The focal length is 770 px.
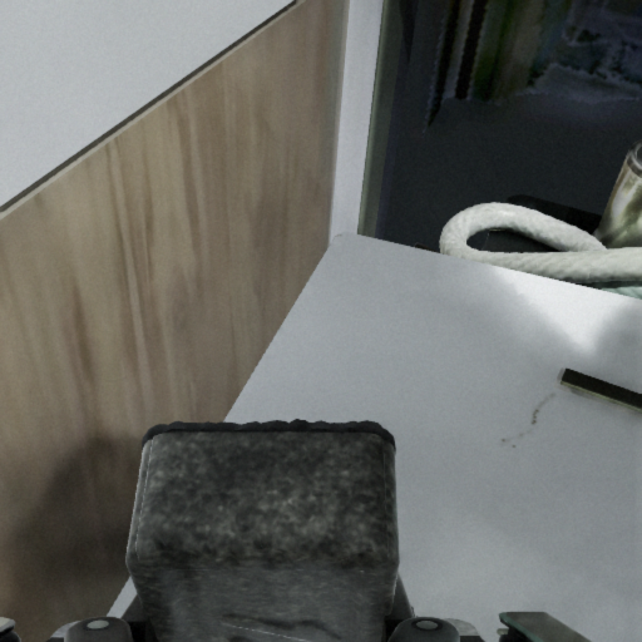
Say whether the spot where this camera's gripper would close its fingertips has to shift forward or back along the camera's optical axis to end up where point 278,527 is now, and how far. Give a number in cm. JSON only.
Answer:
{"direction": "back", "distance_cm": 5.1}

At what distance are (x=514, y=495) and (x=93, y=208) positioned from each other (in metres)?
0.489

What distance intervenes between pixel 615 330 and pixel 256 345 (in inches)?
32.30

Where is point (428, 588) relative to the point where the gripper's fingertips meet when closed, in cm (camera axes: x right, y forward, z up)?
(5.0, 9.0, -2.6)

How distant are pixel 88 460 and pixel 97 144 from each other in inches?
13.76

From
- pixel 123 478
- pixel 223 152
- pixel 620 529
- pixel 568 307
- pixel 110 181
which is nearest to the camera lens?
pixel 620 529

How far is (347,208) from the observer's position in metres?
1.326

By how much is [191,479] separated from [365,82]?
3.648 feet

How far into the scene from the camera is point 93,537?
2.952 ft

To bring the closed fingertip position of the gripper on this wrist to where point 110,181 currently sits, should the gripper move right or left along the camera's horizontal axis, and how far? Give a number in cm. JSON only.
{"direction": "left", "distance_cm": 17.5}

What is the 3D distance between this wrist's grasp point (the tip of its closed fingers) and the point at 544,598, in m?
0.129

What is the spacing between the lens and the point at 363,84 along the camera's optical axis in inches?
46.23

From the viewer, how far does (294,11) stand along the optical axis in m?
0.883

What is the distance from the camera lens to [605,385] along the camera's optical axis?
346 mm

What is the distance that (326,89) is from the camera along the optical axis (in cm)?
105.2

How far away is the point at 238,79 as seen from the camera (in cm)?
82.4

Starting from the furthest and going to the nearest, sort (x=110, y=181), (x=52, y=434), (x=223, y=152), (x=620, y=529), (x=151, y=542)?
(x=223, y=152) > (x=52, y=434) > (x=110, y=181) > (x=620, y=529) > (x=151, y=542)

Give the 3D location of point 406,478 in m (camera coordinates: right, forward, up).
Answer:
(0.035, 0.314, -0.064)

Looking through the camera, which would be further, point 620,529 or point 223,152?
point 223,152

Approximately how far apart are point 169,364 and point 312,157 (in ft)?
1.227

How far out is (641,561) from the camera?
287mm

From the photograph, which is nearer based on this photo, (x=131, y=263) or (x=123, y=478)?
(x=131, y=263)

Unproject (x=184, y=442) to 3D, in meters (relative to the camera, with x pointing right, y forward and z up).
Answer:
(-0.027, 0.151, -0.024)

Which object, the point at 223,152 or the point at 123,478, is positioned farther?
the point at 123,478

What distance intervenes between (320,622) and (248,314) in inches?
36.88

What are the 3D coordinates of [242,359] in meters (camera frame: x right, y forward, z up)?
(-0.115, 1.129, -0.056)

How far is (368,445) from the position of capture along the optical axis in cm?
15.0
